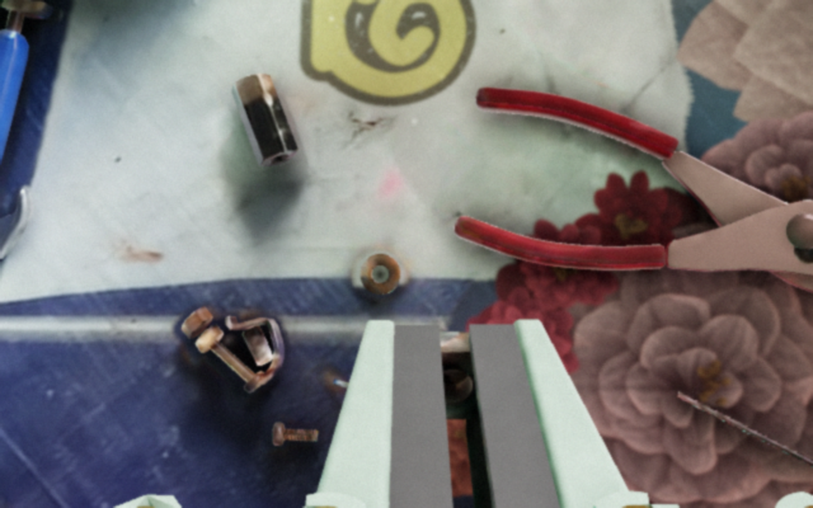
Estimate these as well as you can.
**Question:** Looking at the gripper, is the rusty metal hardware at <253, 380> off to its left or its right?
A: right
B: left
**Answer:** B

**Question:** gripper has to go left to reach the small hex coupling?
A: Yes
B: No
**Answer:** A

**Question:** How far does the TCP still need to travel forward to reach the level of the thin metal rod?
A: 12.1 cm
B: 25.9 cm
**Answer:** A

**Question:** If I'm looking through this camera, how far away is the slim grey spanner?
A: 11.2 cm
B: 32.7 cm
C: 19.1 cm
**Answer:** B

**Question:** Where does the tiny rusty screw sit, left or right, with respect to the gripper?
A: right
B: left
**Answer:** B

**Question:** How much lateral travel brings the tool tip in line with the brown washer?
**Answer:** Left: 1.8 cm.

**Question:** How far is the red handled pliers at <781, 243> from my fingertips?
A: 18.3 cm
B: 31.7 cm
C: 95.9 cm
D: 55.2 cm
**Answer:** A

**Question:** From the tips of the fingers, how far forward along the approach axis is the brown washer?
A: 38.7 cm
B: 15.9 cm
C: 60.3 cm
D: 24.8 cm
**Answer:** B

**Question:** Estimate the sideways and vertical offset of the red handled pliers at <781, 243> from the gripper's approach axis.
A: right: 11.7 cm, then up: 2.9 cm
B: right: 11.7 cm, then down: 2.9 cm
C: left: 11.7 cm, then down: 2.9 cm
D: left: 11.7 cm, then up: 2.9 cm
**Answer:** B

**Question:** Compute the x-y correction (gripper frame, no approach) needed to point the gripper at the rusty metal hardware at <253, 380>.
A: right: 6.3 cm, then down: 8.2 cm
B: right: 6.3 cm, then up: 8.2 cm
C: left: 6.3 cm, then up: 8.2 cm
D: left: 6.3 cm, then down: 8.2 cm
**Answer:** D

